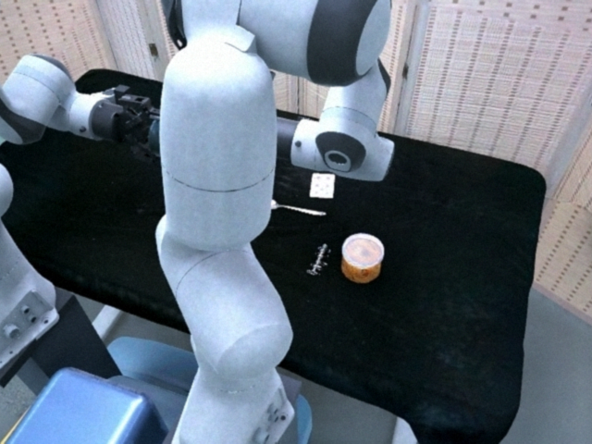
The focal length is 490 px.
Say the depth of the round container at 346,267. Use a full sentence.
From the viewpoint of this photo, the round container at 346,267 is 1.027 meters away.
Say the depth of the point at 483,147. Use a full sentence.
From the viewpoint of this photo, the point at 483,147 is 1.525 meters away.
Say the depth of the point at 86,324. Use a full sentence.
From the viewpoint of this photo, the point at 86,324 is 1.093 meters away.
Say the depth of the point at 462,138. Use a full sentence.
From the viewpoint of this photo, the point at 462,138 is 1.515 meters away.
Say the depth of the point at 576,127. Use a full sentence.
From the viewpoint of this photo, the point at 576,127 is 1.417 meters away.
Say the depth of the point at 448,222. Use a full sentence.
From the viewpoint of this photo, the point at 448,222 is 1.149 meters away.
The round container at 346,267 and the point at 520,5: distance? Use a full sentence.
The segment joining the round container at 346,267 and the point at 520,5 has a length of 0.796 meters.
